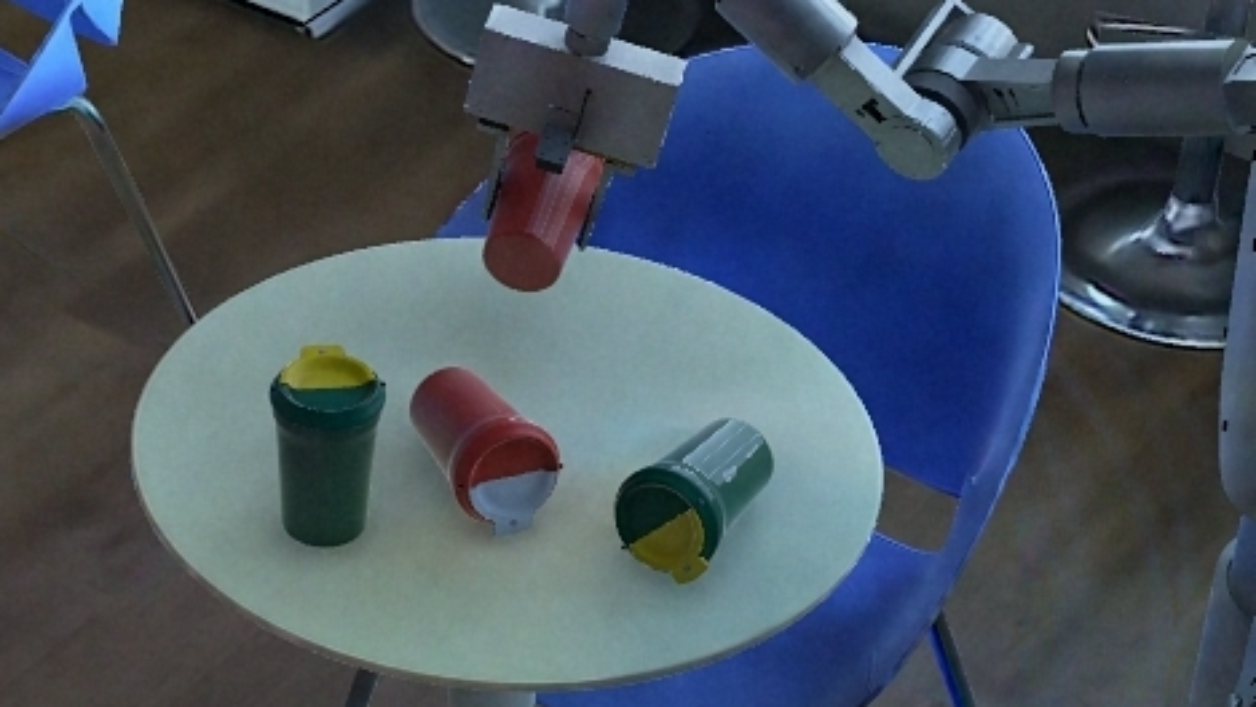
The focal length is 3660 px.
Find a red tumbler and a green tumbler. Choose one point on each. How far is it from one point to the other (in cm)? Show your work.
Red tumbler: pixel (440, 395), depth ≈ 288.4 cm
Green tumbler: pixel (330, 461), depth ≈ 276.8 cm
Difference across the image ≈ 9.7 cm
Depth difference = 288.4 - 276.8 = 11.6 cm
Total distance = √(difference across the image² + depth difference²) = √(9.7² + 11.6²) = 15.1 cm
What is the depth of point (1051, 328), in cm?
305.9
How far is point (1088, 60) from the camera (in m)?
2.87
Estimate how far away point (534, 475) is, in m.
2.84
